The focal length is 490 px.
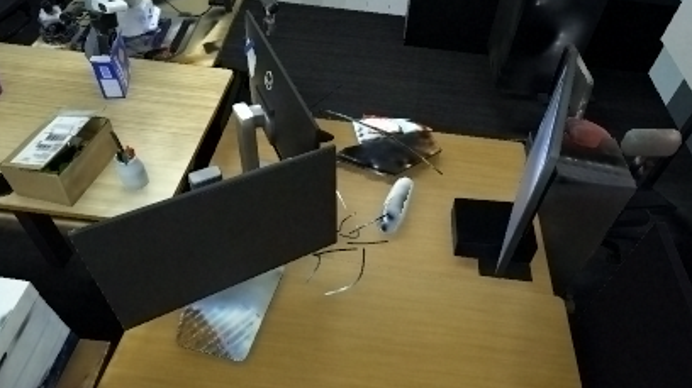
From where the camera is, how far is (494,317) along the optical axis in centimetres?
127.3

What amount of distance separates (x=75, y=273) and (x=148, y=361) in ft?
3.970

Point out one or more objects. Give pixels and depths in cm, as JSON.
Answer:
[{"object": "brown cardboard box", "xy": [19, 163], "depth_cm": 124.5}, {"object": "large white box", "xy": [46, 332], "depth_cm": 113.9}, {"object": "monitor", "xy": [231, 253], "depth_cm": 112.6}]

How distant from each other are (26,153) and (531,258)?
1.370m

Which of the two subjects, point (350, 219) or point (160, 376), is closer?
point (160, 376)

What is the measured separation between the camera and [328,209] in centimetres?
118.8

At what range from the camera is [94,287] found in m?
2.125

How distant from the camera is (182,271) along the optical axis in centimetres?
109.0

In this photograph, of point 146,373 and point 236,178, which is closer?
point 236,178

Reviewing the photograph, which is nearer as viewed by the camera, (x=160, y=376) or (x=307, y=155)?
(x=307, y=155)

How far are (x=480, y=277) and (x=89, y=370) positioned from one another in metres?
1.014

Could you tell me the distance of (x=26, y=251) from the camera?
2.222 m

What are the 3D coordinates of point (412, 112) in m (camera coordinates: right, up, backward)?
(0.413, 0.501, -2.955)

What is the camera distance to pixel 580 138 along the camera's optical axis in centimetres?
164.6

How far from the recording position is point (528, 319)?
1.273 metres

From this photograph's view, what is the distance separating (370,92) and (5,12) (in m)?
2.019

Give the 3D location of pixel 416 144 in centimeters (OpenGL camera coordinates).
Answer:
(24.3, 17.1, -166.6)

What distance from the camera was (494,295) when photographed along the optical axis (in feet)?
4.310
